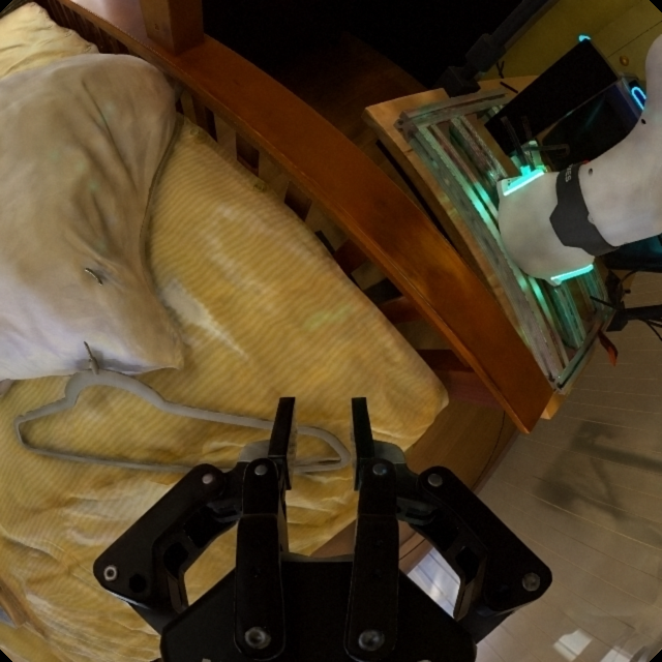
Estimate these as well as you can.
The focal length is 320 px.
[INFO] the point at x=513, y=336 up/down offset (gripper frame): 0.036 m down
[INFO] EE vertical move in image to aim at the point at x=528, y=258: Up
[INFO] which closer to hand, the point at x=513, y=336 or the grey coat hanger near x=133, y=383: The grey coat hanger near x=133, y=383
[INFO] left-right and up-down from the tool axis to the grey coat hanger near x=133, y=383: 0.160 m left; 0.041 m down
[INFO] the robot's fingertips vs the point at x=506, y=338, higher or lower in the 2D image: Lower
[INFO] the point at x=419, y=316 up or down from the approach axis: Down
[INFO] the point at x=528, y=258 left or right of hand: Right
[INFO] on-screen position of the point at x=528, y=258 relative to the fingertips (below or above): Above
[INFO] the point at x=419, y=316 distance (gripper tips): 0.244 m
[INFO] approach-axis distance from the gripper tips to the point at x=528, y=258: 0.265 m
